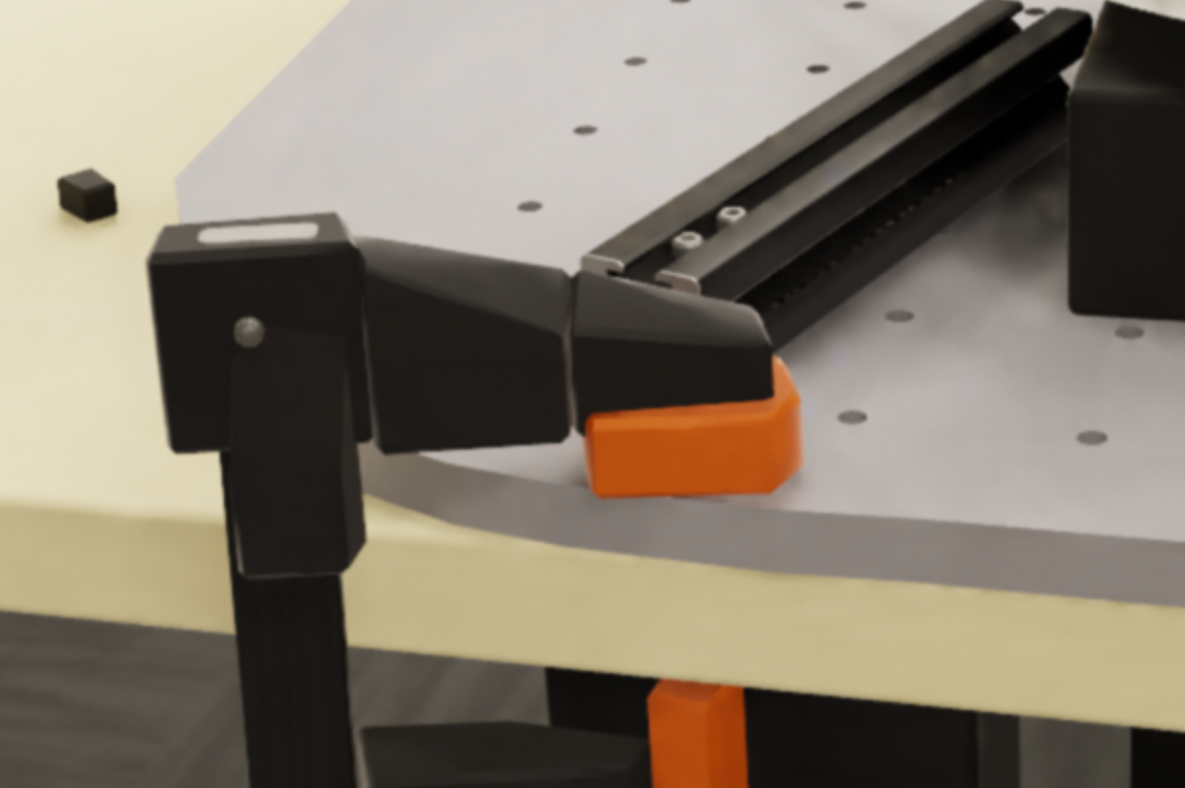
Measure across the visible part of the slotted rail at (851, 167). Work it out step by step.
Actual size ≈ 3.4 cm
Edges: (814, 109), (908, 256)
Apparent size = √((908 - 814)² + (256 - 109)²) = 174 px
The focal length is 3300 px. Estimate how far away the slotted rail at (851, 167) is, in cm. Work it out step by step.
Distance = focal length × actual size / apparent size = 3300 × 3.4 / 174 = 64.5 cm
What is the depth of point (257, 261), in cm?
53.9
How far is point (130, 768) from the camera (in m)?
1.949
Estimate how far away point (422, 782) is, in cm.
57.0
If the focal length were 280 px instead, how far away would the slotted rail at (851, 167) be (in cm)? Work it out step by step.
Distance = focal length × actual size / apparent size = 280 × 3.4 / 174 = 5.5 cm
